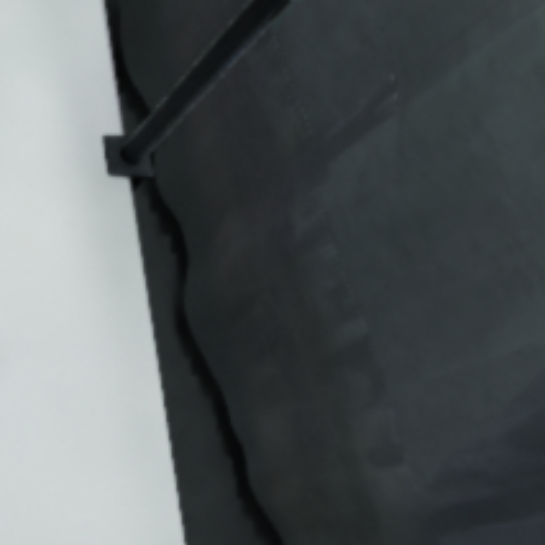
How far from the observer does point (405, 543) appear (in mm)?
1228

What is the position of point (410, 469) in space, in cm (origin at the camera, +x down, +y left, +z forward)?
(28.3, -19.2, 117.0)

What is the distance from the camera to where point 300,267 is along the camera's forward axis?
1.279 metres

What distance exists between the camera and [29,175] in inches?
28.33

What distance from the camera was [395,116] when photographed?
3.670 ft

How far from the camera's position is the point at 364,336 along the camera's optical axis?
1223 millimetres

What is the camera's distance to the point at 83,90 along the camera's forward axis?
79.0 cm

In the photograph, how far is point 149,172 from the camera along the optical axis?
0.786 meters

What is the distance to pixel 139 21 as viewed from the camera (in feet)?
5.480

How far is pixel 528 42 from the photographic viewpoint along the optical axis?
934 millimetres

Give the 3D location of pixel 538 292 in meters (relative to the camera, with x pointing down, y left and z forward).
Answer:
(0.024, -0.309, 0.985)
